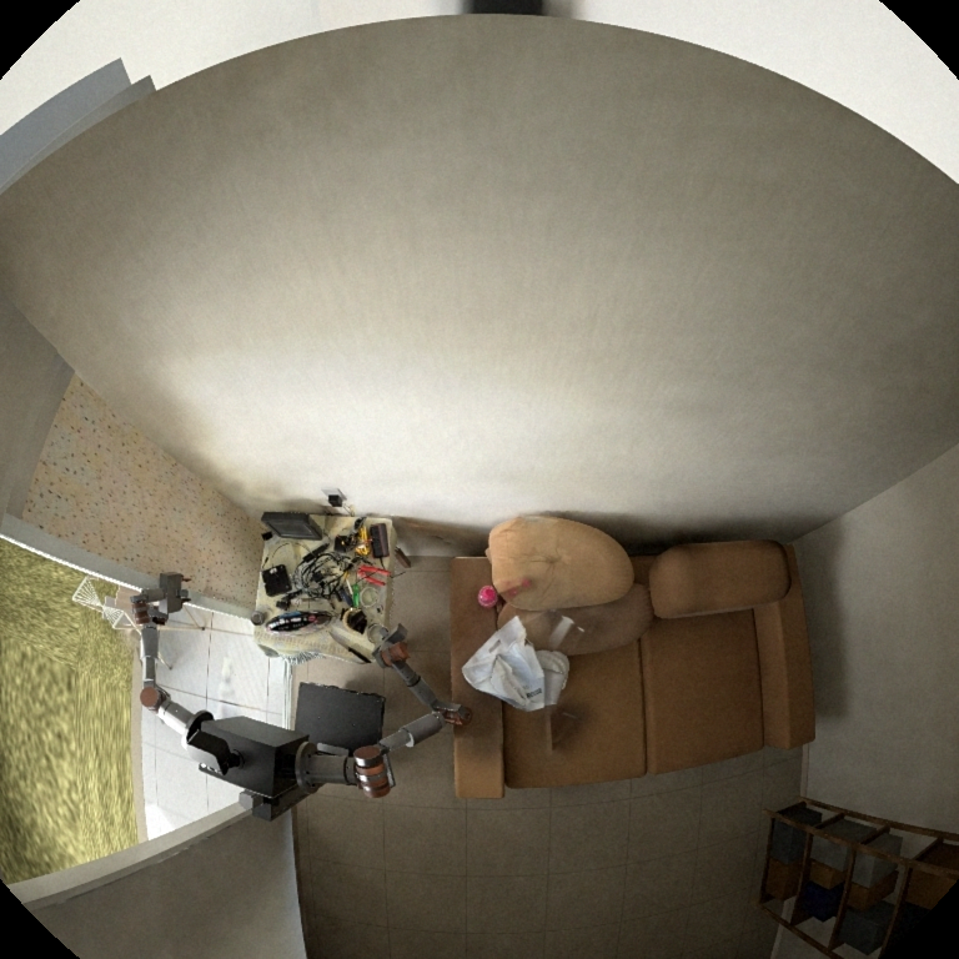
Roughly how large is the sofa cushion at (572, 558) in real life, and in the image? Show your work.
Real size ≈ 61.3 cm
Opposite edges: (492, 566), (628, 554)
Size in pixels = √((628 − 492)² + (566 − 554)²) = 137 px
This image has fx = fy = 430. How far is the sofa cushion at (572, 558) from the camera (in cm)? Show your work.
Depth = focal length × real size / size in pixels = 430 × 61.3 / 137 = 192.4 cm
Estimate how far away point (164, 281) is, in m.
0.643
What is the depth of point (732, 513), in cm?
194.4
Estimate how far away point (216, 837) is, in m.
1.185
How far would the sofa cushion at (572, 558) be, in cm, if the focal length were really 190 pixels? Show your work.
Depth = focal length × real size / size in pixels = 190 × 61.3 / 137 = 85.0 cm
